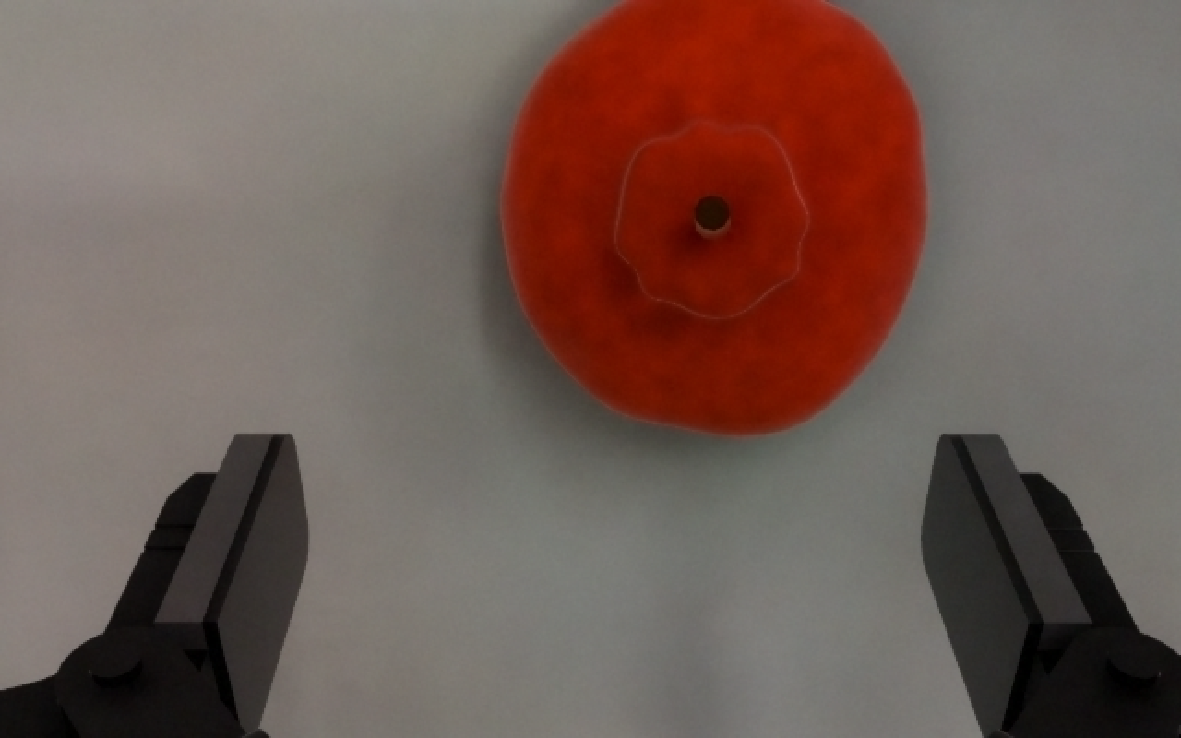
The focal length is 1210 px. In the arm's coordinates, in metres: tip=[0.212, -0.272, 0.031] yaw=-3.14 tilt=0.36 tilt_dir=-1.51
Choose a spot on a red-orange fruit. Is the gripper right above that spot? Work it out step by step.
Red-orange fruit: at (670, 268)
Going straight down, the gripper lands at: (615, 378)
Offset right in the picture ≈ 0.009 m
Offset up in the picture ≈ 0.024 m
Picture right, in the arm's axes = (cos(yaw), sin(yaw)) = (cos(-3.14), sin(-3.14)) = (-1.000, -0.002)
Picture up, in the arm's axes = (-sin(yaw), cos(yaw)) = (0.002, -1.000)
Move = offset right × picture right + offset up × picture up = 0.009 × (-1.000, -0.002) + 0.024 × (0.002, -1.000) = (-0.009, -0.024) m
Goal = tip + move = (0.212, -0.272) + (-0.009, -0.024) = (0.203, -0.296) m
Distance to move = √((-0.009)² + (-0.024)²) = 0.026 m
Lined up (within 0.02 m)? 0.026 ≥ 0.02, so no
